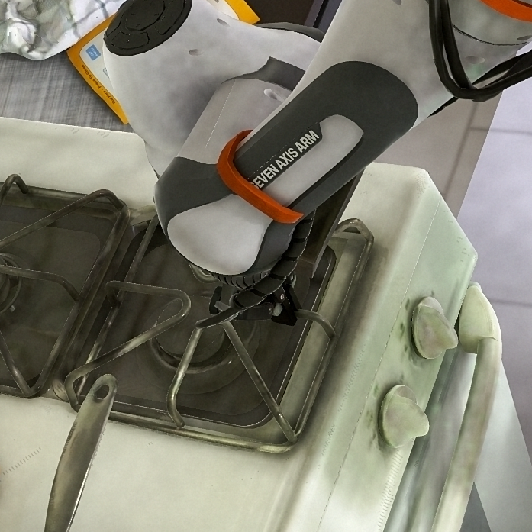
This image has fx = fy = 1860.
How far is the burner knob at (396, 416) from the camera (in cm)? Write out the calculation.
Actual size: about 3.8 cm
Edge pixels: (377, 426), (418, 406)
Size in pixels = sqrt((418 - 377)^2 + (426 - 406)^2) = 46 px
Distance from the camera = focal length * actual size / size in pixels = 1860 * 3.8 / 46 = 153.7 cm
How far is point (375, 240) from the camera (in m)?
1.600
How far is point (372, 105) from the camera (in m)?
1.075
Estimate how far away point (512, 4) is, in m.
0.997
